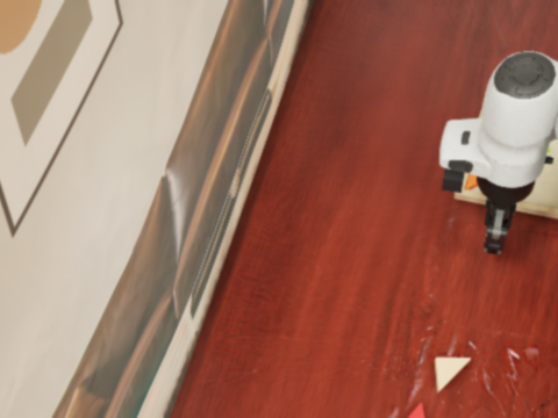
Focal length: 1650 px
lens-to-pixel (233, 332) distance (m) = 2.21
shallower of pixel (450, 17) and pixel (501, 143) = pixel (501, 143)
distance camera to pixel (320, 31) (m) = 2.53
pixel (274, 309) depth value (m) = 2.22
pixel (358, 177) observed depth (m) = 2.35
